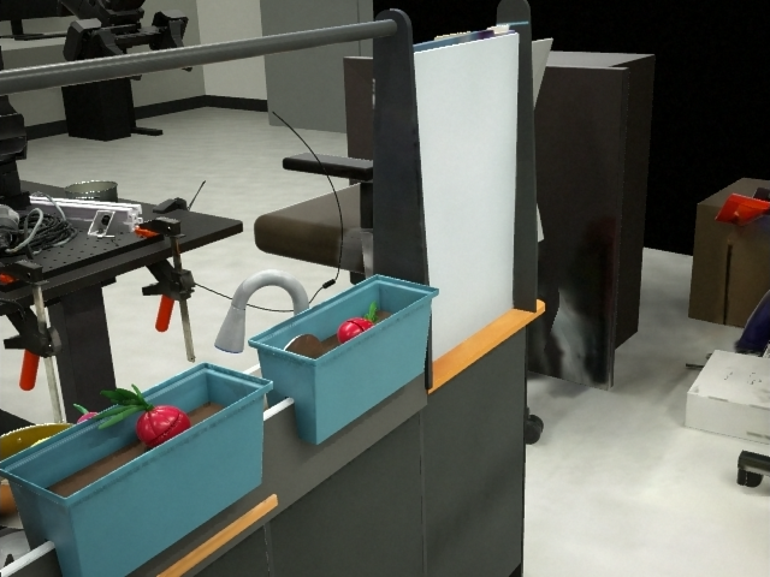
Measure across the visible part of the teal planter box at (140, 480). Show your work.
Actual size ~ 25.1 cm
Edges: (26, 536), (263, 420)
Apparent size = sqrt((263 - 26)**2 + (536 - 420)**2) = 264 px
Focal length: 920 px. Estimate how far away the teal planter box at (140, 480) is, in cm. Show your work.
Distance = focal length * actual size / apparent size = 920 * 25.1 / 264 = 87.5 cm
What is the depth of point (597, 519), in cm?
198.6
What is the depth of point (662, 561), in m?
1.842
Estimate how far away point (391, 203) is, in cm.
125.0
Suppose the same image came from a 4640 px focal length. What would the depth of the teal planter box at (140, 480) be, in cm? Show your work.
Distance = focal length * actual size / apparent size = 4640 * 25.1 / 264 = 441.2 cm
